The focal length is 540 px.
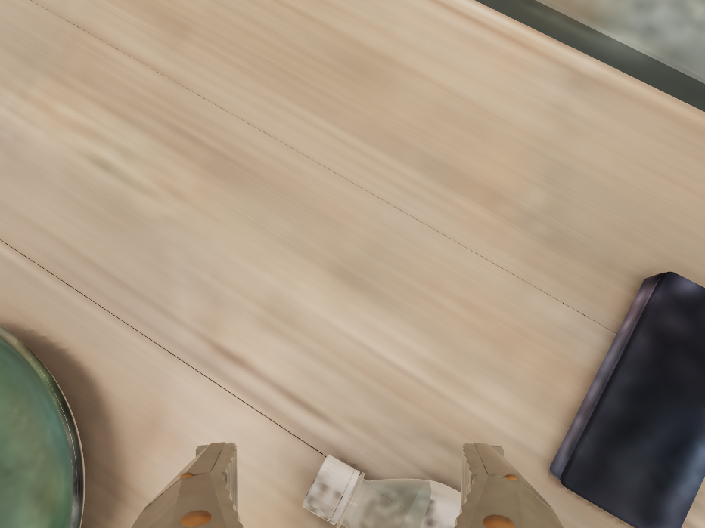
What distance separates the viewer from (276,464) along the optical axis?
0.31m

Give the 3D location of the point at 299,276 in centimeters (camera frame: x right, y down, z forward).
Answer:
(-3.3, 0.8, 33.2)

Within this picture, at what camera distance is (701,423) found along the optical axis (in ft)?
0.89

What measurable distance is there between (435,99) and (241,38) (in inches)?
5.44

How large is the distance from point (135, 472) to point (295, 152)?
22.0cm

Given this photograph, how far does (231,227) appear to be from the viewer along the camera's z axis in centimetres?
34.1

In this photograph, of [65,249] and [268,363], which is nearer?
[268,363]

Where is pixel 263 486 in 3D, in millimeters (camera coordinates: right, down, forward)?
(-52, 130, 312)

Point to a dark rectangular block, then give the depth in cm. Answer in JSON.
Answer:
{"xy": [655, 404], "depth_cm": 27.6}

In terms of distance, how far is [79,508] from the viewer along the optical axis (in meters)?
0.27

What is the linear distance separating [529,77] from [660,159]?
9.4cm

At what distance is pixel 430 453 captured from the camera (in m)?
0.31

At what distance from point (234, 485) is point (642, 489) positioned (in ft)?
0.69

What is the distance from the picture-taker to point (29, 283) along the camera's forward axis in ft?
1.13

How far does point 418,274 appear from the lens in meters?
0.33

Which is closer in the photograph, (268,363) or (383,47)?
(268,363)

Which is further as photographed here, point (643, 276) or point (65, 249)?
point (65, 249)

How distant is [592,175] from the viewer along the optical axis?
330mm
